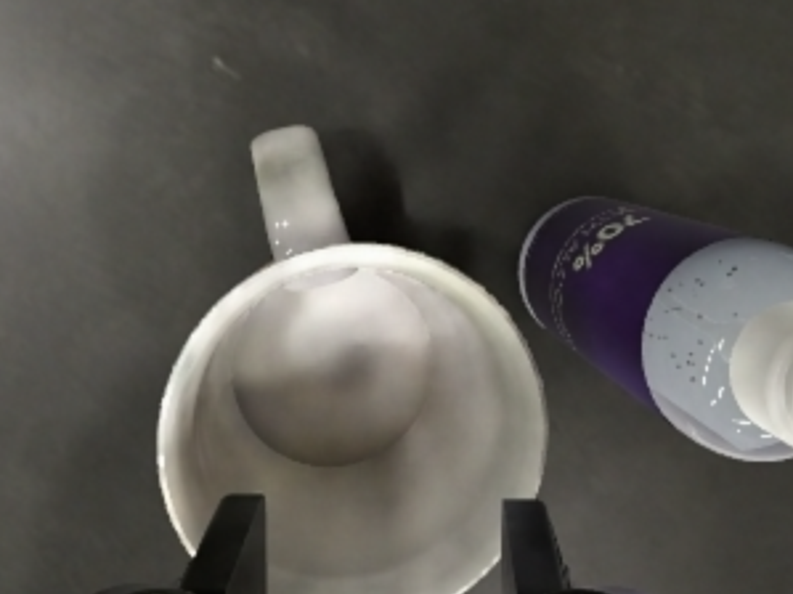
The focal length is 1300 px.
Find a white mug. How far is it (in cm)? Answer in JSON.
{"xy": [388, 491], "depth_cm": 37.6}
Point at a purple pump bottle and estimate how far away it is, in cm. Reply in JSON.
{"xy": [762, 322], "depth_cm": 25.4}
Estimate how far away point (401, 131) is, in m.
0.405
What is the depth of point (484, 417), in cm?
35.1
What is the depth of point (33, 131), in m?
0.389
